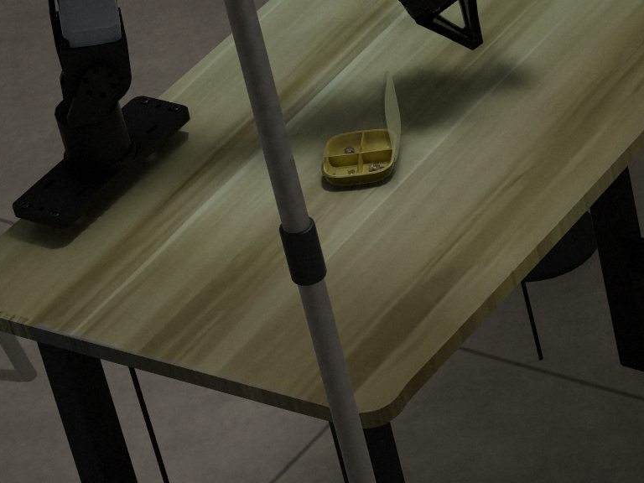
Input: Tell me the distance between the surface at (170, 7) and the surface at (451, 440).
A) 0.79 metres B) 1.19 metres C) 0.53 metres
Output: B)
Input: Depth-wise, the surface at (351, 481) or the surface at (471, 370): which comes first?
A) the surface at (351, 481) B) the surface at (471, 370)
Output: A)
Input: I need to know which is nearer the camera, the surface at (542, 363) or the surface at (77, 89).
A) the surface at (542, 363) B) the surface at (77, 89)
Output: B)
